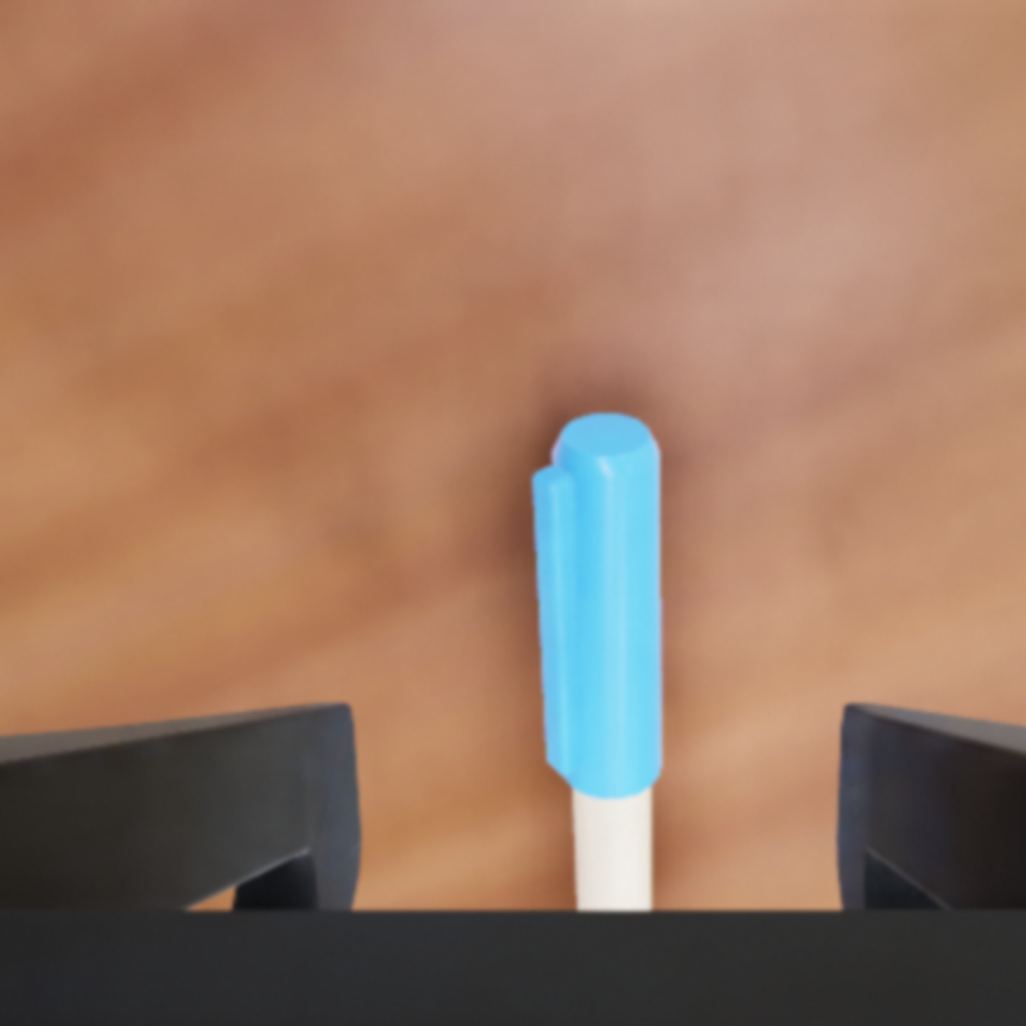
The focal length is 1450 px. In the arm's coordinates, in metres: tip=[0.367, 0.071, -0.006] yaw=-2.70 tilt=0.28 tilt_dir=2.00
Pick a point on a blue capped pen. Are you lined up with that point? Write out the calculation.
Blue capped pen: pixel (585, 725)
Where the gripper would land: (604, 679)
Error right in the picture ~ -0.002 m
Error up in the picture ~ -0.006 m
Picture right, in the arm's axes = (cos(yaw), sin(yaw)) = (cos(-2.70), sin(-2.70)) = (-0.904, -0.427)
Picture up, in the arm's axes = (-sin(yaw), cos(yaw)) = (0.427, -0.904)
Move = error right * picture right + error up * picture up = -0.002 * (-0.904, -0.427) + (-0.006) * (0.427, -0.904) = (-0.001, 0.006) m
Target = tip + move = (0.367, 0.071) + (-0.001, 0.006) = (0.366, 0.077) m
Length of the move = sqrt((-0.001)**2 + 0.006**2) = 0.006 m
Lined up (within 0.02 m)? 0.006 < 0.02, so yes
